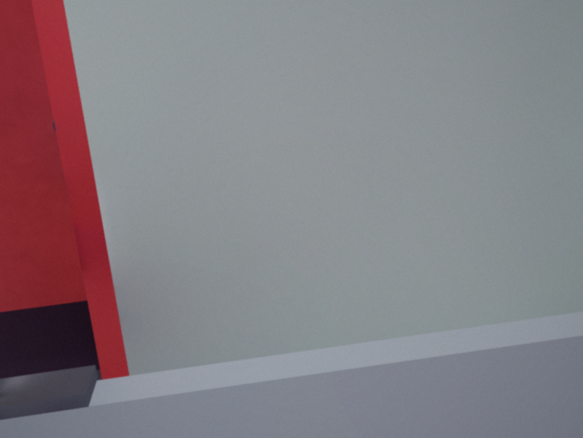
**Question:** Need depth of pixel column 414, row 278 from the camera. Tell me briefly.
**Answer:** 1.25 metres, roughly.

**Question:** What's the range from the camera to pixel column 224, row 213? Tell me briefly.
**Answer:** Roughly 1.20 metres.

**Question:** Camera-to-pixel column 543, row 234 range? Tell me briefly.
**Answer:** 1.26 metres, roughly.

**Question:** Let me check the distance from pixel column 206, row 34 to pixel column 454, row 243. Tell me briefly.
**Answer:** About 0.49 metres, straight-line.

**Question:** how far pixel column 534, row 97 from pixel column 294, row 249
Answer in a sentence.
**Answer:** I'd say 0.42 metres.

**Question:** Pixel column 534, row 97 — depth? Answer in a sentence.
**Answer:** I'd estimate 1.20 metres.

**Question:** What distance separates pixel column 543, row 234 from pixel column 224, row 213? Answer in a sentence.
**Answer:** They're about 0.50 metres apart.

